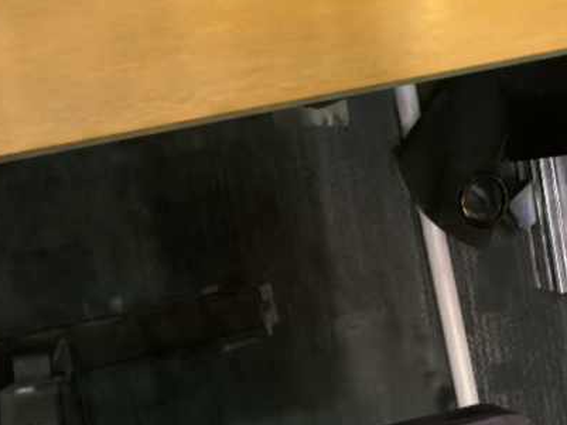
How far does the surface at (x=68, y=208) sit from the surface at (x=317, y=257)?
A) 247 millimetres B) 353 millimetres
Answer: B
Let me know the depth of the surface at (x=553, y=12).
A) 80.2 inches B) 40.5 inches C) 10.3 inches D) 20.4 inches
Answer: C
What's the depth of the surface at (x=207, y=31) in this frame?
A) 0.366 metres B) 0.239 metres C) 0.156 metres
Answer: B
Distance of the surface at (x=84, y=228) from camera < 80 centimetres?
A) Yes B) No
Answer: B
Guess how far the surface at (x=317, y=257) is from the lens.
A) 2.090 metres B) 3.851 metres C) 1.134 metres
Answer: C
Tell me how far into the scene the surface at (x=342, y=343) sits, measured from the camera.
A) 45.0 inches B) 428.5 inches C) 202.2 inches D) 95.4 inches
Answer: A
